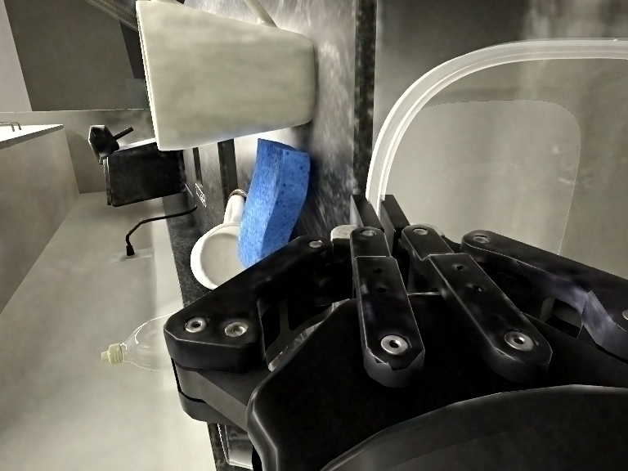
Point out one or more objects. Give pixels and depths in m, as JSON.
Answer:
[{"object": "blue sponge", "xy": [269, 232], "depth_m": 0.301}, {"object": "cupboard door", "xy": [10, 139], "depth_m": 1.027}, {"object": "cream mug", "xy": [184, 56], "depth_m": 0.219}, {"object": "black kitchen appliance", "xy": [157, 177], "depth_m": 1.402}]

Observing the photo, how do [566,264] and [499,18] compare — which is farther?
[499,18]

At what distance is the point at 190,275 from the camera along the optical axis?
0.926 meters

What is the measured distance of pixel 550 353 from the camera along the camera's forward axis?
0.073 meters

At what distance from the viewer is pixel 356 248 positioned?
0.387 ft

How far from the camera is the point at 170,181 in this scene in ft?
4.676

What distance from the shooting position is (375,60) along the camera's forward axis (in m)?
0.221

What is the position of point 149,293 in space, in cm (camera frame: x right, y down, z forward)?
(-38.0, 13.5, 87.1)

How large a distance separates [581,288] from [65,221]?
1686 mm

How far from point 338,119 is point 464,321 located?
188 millimetres

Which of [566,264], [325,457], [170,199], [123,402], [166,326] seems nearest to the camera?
[325,457]

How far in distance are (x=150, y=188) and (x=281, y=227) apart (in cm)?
125.8

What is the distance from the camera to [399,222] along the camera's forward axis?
0.141m

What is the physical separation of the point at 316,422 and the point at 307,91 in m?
0.240

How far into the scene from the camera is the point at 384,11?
0.214m

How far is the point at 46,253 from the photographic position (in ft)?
3.685

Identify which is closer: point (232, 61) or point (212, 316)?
point (212, 316)

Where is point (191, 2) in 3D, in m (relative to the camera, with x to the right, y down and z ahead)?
(-0.232, -0.441, 0.717)
